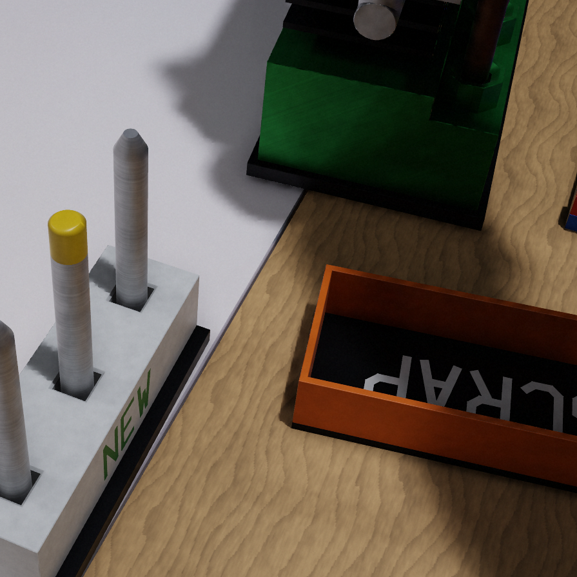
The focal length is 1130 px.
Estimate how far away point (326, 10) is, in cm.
50.3
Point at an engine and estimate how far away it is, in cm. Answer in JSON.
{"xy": [359, 43], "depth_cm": 50.5}
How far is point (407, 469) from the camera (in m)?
0.427
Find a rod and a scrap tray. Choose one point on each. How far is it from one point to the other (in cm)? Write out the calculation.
Rod: pixel (129, 243), depth ≈ 40.9 cm
Scrap tray: pixel (463, 405), depth ≈ 44.4 cm
Gap in the image plane ≈ 14.4 cm
Depth gap = 44.4 - 40.9 = 3.5 cm
Distance = √(gap in the image plane² + depth gap²) = √(14.4² + 3.5²) = 14.8 cm
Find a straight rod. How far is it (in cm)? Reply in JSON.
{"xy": [479, 44], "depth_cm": 48.0}
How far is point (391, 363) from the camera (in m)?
0.458
